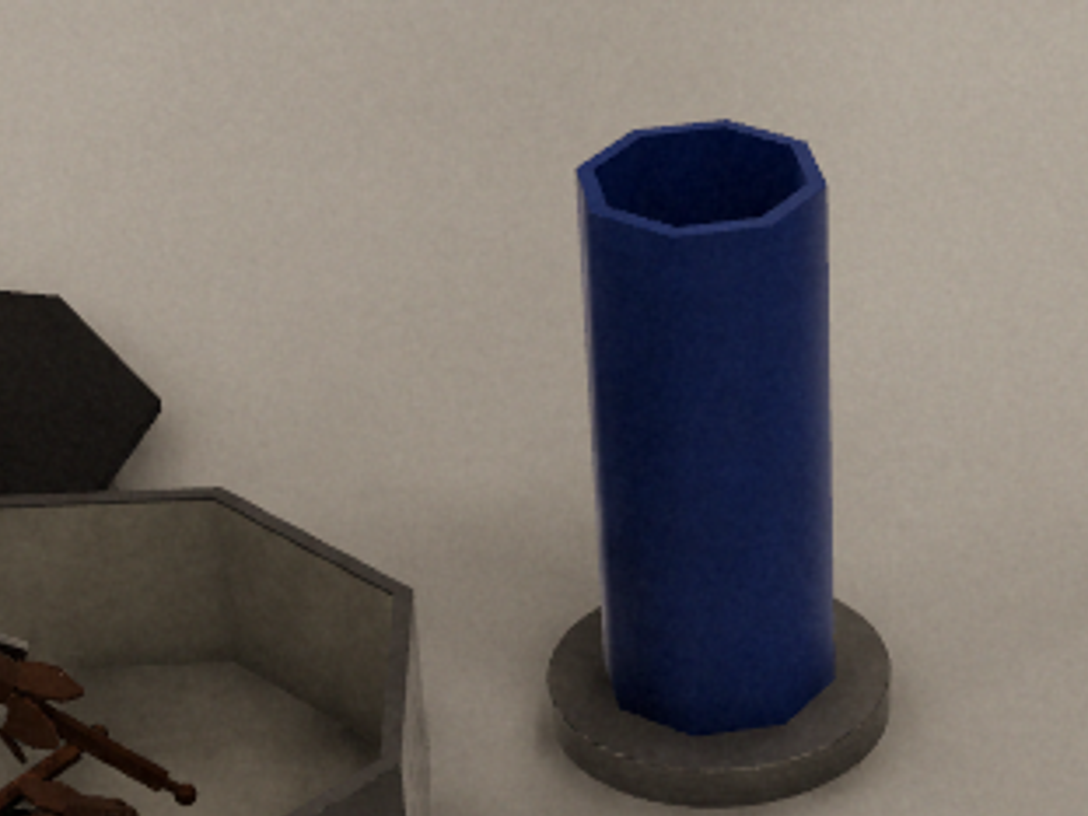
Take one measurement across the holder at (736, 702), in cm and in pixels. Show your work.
Real size ≈ 14.0 cm
Edge pixels: (673, 126), (730, 808)
Size in the image = sqrt((730 - 673)^2 + (808 - 126)^2) = 684 px
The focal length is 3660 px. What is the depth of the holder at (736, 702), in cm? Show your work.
Distance from the camera = focal length * real size / size in the image = 3660 * 14.0 / 684 = 74.9 cm
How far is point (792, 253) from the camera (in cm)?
71.2
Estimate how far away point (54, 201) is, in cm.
100.1
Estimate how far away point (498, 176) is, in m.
1.003
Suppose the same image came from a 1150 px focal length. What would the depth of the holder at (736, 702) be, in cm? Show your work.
Distance from the camera = focal length * real size / size in the image = 1150 * 14.0 / 684 = 23.5 cm
